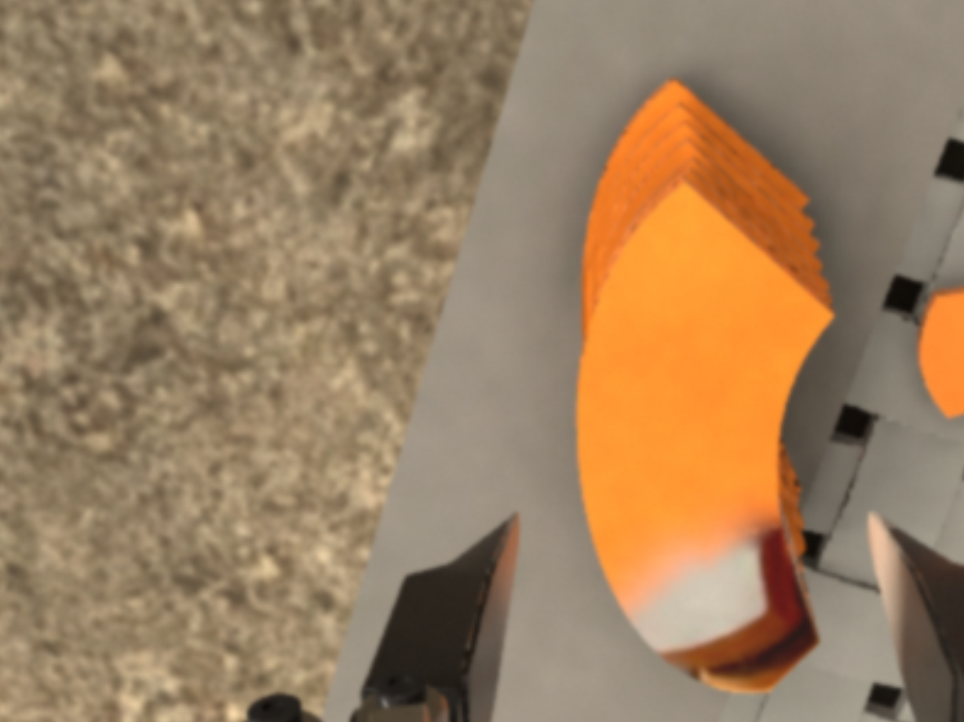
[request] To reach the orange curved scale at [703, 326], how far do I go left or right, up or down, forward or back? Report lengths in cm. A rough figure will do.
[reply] 0 centimetres to the right, 2 centimetres up and 4 centimetres forward.
